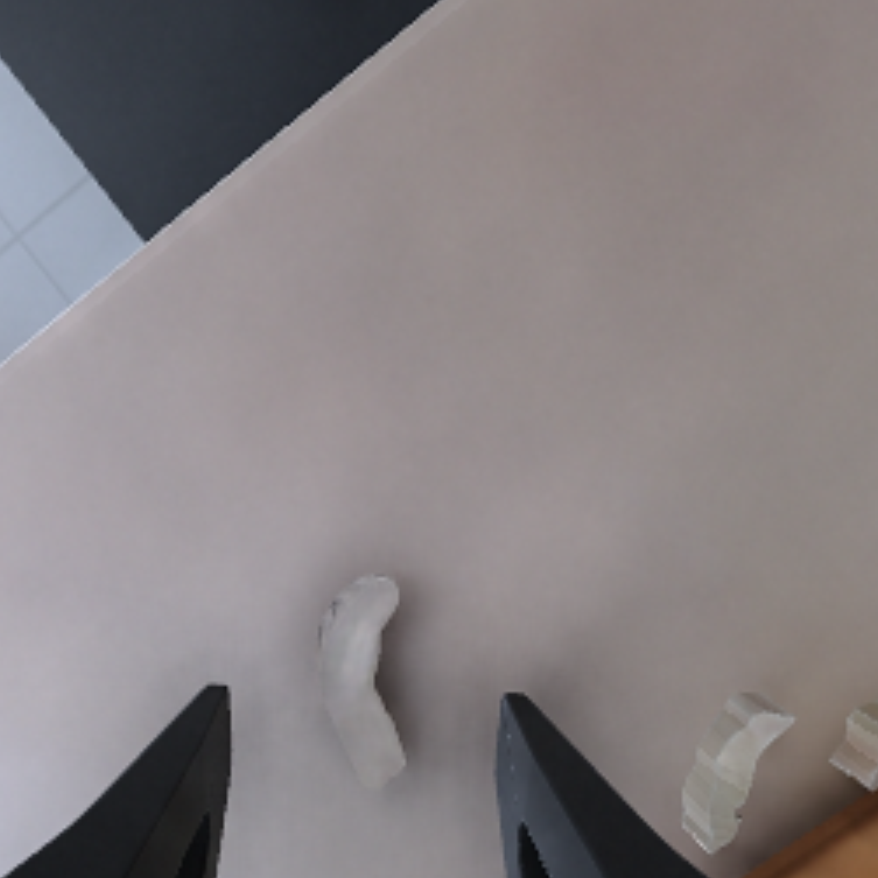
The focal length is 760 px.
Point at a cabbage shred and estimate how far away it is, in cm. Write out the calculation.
Location: (365, 711)
Edge pixels: (354, 581), (363, 783)
Size in the image = √((363 − 354)² + (783 − 581)²) = 202 px
True size ≈ 2.9 cm
Depth = focal length × true size / size in the image = 760 × 2.9 / 202 = 10.9 cm
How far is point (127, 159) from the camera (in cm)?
64.2
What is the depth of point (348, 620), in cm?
10.5
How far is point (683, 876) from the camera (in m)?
0.06
